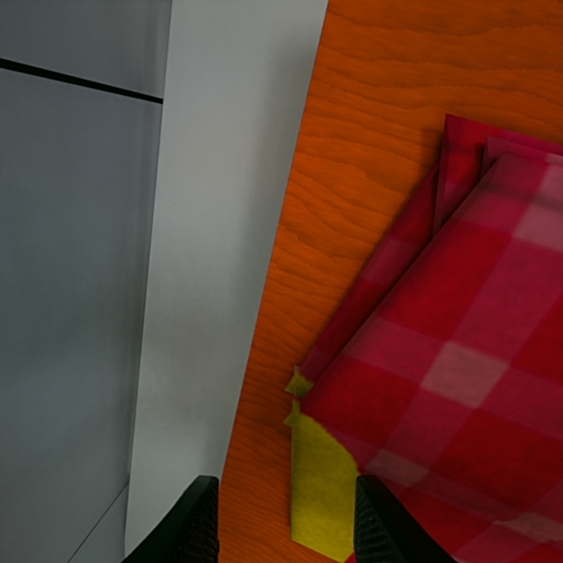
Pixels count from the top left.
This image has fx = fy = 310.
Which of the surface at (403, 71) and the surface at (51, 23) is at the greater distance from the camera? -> surface at (51, 23)
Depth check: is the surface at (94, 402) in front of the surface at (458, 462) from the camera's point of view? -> no
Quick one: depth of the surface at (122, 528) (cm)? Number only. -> 39.0
